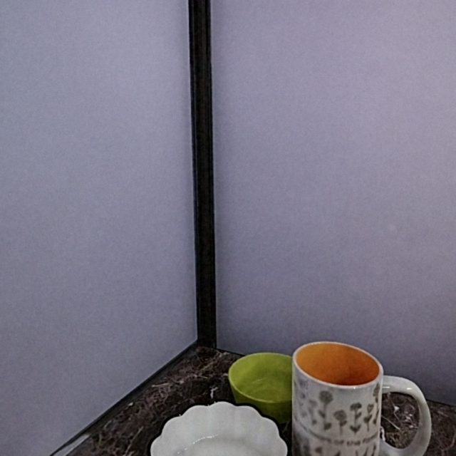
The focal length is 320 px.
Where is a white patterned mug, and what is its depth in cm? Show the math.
Location: (348, 387)
Edges: (292, 398), (424, 398)
Apparent size = 424 − 292 = 132 px
Actual size ≈ 12.3 cm
Depth = focal length × actual size / apparent size = 320 × 12.3 / 132 = 29.8 cm
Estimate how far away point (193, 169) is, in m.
0.638
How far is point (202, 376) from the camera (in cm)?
51.6
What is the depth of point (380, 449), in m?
0.321
